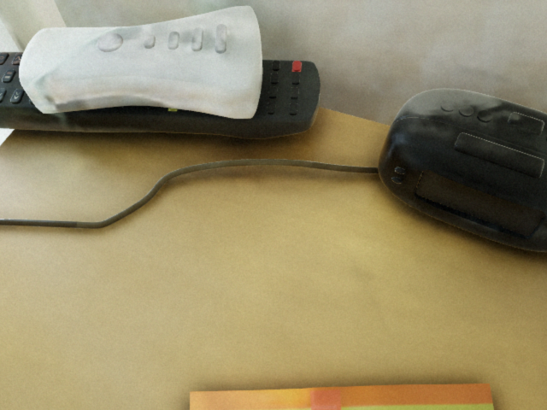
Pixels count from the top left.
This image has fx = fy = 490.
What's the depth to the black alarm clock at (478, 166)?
Estimated at 0.221 m.
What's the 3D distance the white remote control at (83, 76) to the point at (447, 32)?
~0.199 m
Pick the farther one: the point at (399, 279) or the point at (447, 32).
The farther one is the point at (447, 32).
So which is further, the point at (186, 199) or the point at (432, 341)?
The point at (186, 199) is further.
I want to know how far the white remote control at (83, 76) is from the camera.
0.250 m from the camera.
